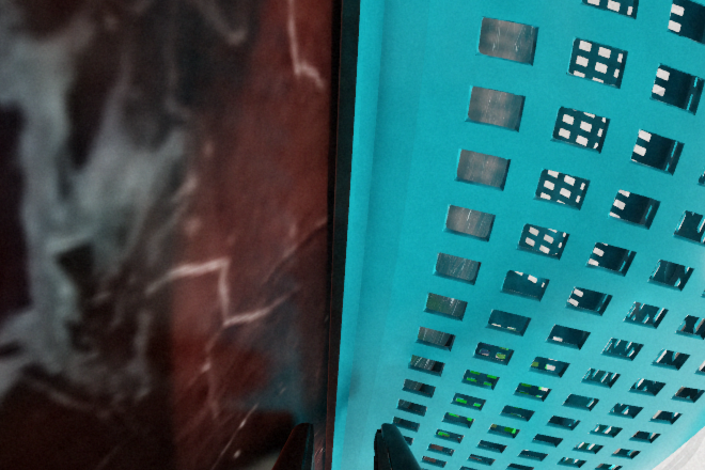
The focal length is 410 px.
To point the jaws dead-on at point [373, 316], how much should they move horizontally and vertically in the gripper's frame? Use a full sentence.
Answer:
It's 0.6 cm to the right and 3.3 cm up in the gripper's frame.
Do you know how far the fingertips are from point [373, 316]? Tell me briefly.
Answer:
Measured from the fingertips, point [373, 316] is 3.5 cm away.
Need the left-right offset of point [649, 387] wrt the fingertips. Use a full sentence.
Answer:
The left/right displacement of point [649, 387] relative to the tool tip is 12.2 cm to the right.
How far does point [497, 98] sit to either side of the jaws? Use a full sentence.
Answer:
The sideways correction needed to align the end effector with point [497, 98] is 6.8 cm to the right.
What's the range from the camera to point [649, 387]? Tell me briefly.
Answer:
Point [649, 387] is at a depth of 12.0 cm.
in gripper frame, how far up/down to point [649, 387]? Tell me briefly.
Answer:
Move the gripper 1.9 cm down.
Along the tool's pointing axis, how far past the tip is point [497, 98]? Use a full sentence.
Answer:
Moving straight along its axis, the tool tip reaches the level of point [497, 98] after 11.2 cm.
